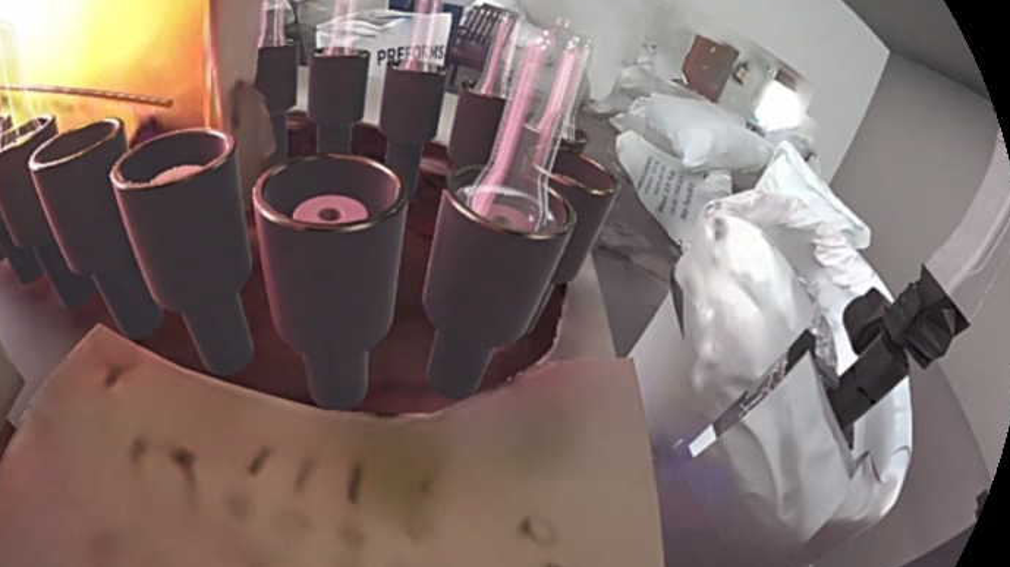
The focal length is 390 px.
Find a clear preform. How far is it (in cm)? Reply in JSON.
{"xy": [540, 85], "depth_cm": 8.1}
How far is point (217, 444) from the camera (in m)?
0.09
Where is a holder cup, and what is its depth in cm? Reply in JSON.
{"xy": [499, 270], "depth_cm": 10.2}
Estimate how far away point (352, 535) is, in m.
0.08
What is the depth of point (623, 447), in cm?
12.1
